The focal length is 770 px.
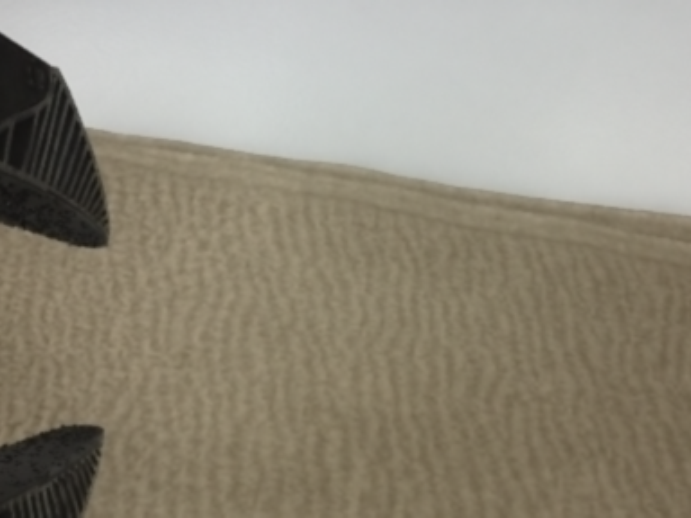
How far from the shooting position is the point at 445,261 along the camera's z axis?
1.013 ft

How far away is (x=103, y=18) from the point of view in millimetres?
373

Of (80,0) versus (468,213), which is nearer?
(468,213)

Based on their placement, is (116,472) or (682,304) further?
(682,304)

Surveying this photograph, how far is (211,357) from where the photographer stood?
28.8 cm

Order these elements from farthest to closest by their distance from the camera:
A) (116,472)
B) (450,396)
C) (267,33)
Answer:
(267,33)
(450,396)
(116,472)

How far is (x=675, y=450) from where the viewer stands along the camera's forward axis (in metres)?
0.278

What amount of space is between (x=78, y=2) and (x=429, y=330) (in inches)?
9.35

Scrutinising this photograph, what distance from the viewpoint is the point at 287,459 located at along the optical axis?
27.3 cm

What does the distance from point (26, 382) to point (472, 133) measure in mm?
214

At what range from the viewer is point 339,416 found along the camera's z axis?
281 mm

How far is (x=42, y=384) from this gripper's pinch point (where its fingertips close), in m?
0.096

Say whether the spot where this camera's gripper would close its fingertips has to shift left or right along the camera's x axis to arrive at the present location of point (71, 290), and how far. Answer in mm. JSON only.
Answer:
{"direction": "left", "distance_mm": 39}

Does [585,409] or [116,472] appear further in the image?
[585,409]

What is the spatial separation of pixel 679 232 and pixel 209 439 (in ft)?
0.695

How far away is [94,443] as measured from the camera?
0.181 metres

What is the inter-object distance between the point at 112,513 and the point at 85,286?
8.9 centimetres

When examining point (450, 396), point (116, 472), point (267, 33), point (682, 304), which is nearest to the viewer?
point (116, 472)

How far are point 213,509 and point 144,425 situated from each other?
41 millimetres

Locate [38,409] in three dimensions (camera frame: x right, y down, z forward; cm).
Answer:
(-11.0, 5.4, 27.6)

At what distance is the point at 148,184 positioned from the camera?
1.040ft

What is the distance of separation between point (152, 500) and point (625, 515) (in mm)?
162

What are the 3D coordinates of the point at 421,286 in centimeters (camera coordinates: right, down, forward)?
(3.0, 1.1, 30.3)

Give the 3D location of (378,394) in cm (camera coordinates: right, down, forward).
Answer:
(1.2, 5.0, 28.3)

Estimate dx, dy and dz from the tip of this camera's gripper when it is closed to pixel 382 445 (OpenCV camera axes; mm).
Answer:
(79, 48, 76)

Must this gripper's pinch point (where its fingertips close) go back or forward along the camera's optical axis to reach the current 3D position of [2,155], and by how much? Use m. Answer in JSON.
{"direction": "back", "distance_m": 0.062}

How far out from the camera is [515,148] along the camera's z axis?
0.348 meters
